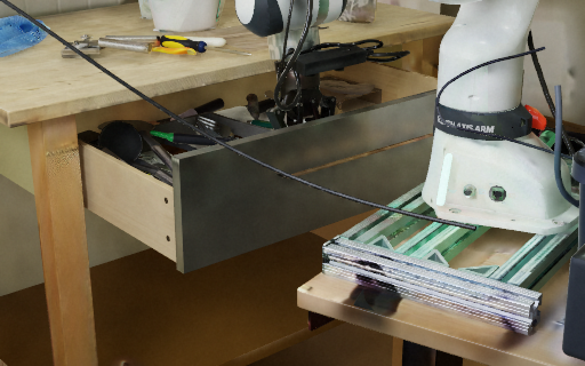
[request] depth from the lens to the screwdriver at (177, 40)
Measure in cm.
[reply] 185 cm.
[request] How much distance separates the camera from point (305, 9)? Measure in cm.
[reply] 153 cm.
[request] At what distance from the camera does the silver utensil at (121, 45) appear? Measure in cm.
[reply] 179 cm.
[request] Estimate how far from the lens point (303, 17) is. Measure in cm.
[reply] 154 cm.
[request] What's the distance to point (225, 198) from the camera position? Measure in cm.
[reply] 149 cm.
